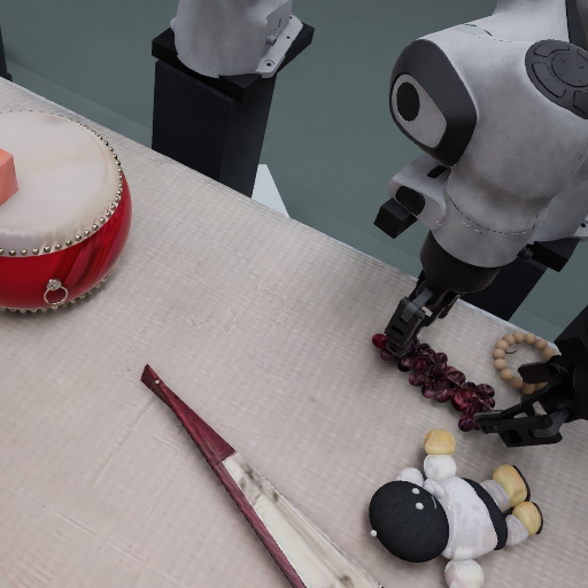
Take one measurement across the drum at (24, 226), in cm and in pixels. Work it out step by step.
Real size: about 23.0 cm
Opposite edges: (24, 111), (24, 312)
Size in pixels = 312 - 111 = 201 px
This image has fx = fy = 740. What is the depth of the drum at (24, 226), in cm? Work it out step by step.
Distance from the camera = focal length * real size / size in pixels = 740 * 23.0 / 201 = 84.7 cm
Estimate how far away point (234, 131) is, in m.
1.165
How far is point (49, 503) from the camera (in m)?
0.719
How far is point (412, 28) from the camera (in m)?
2.431
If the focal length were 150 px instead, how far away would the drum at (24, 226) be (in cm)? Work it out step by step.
Distance from the camera = focal length * real size / size in pixels = 150 * 23.0 / 201 = 17.2 cm
